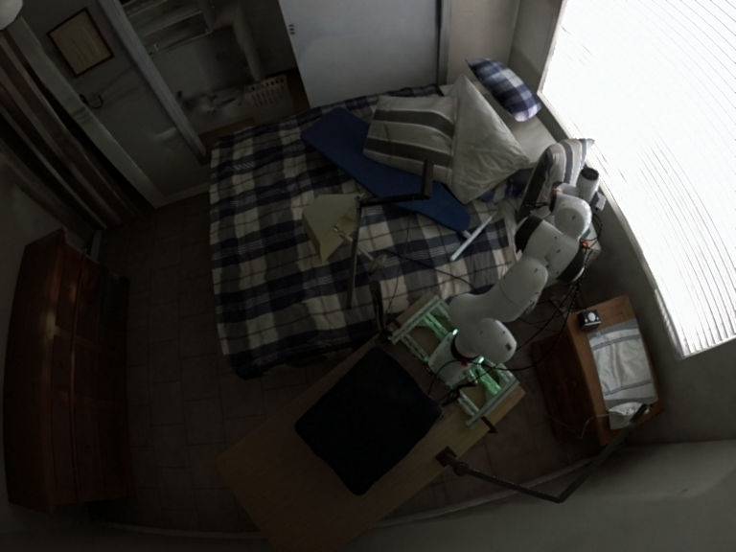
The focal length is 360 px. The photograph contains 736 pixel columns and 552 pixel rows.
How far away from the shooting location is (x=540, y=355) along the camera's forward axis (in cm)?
193.6

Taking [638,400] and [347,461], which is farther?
[638,400]

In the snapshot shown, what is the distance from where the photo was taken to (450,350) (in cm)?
125.9

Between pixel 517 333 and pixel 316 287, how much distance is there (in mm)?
1320

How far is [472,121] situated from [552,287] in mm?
1297

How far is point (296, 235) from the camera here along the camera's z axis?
5.703 ft

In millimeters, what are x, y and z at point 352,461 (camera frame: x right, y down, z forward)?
(-55, 648, 1132)

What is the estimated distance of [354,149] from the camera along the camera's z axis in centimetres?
179.4

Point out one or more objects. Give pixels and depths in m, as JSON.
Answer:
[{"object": "blue plaid pillow", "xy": [521, 103], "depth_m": 1.536}, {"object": "plain pillow", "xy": [485, 150], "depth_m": 1.546}, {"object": "black rounded square", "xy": [376, 395], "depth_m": 1.220}, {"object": "striped pillow", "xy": [409, 137], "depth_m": 1.637}, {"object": "brown wooden furniture", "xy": [561, 393], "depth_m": 1.736}, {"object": "towel", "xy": [627, 348], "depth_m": 1.398}]

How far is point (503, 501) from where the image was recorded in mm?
1544

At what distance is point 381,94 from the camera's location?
2138 mm

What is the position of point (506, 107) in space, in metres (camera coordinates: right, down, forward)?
(0.687, -0.834, 1.544)

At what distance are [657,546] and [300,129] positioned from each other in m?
2.522

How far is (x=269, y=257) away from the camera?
5.602 ft

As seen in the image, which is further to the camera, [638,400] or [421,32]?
[421,32]

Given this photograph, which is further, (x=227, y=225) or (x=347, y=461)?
(x=227, y=225)

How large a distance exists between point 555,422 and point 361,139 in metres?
1.964

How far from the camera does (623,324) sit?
1.449 metres
